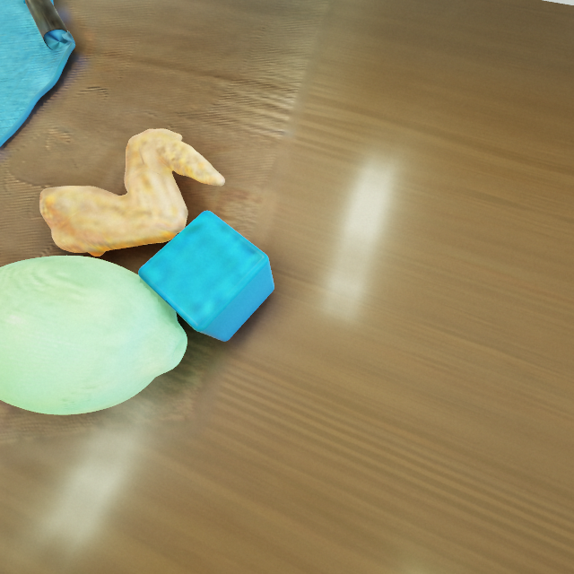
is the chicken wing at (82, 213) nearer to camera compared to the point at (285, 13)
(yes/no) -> yes
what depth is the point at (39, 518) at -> 77 millimetres
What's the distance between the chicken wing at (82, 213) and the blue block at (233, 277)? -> 74 millimetres
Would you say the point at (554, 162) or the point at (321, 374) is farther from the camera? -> the point at (554, 162)
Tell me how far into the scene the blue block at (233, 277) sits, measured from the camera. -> 70 millimetres
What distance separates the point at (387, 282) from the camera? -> 101 millimetres
